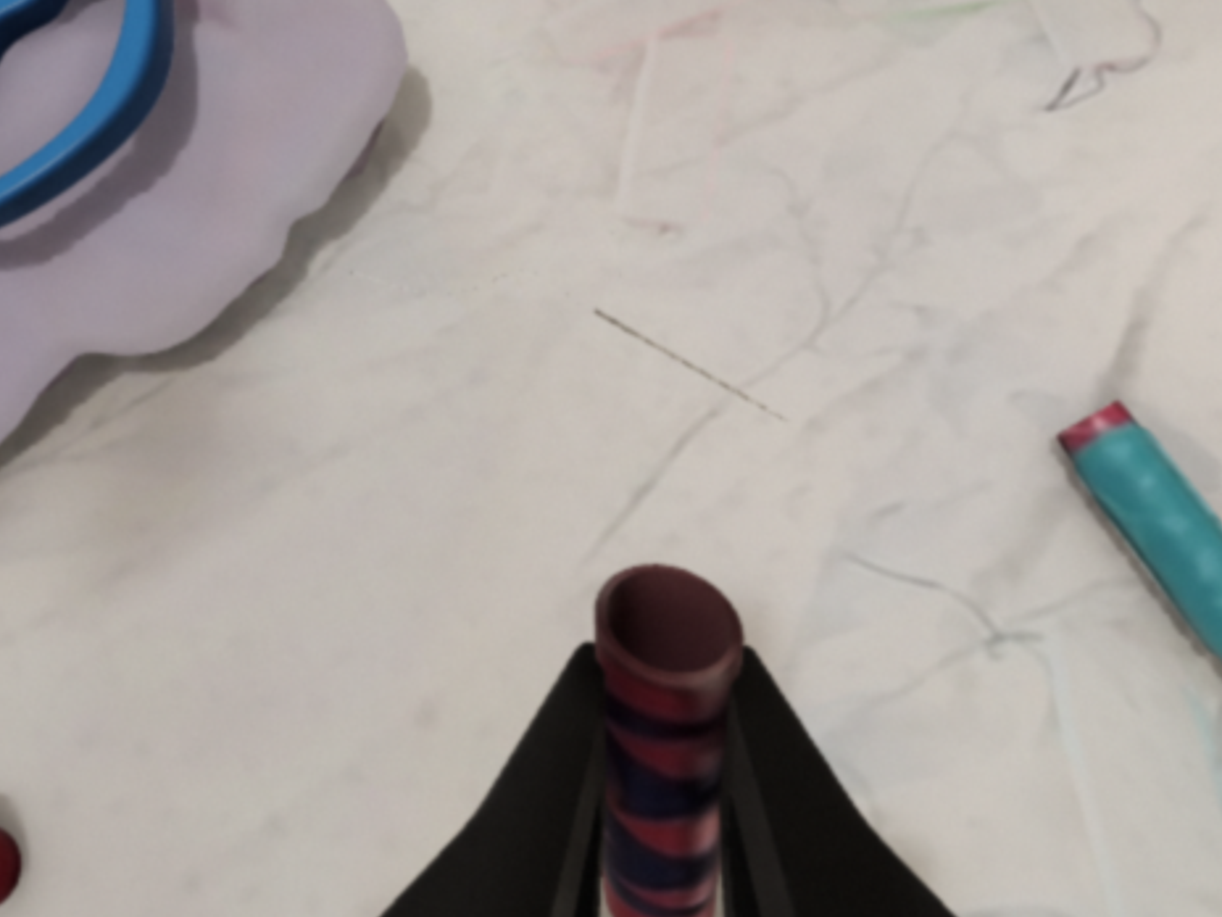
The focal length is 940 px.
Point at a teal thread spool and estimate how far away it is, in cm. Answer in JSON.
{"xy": [1178, 523], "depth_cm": 18.3}
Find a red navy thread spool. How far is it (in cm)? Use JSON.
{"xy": [672, 762], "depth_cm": 9.6}
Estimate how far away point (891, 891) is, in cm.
6.2
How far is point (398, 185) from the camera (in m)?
0.239
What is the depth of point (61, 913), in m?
0.173
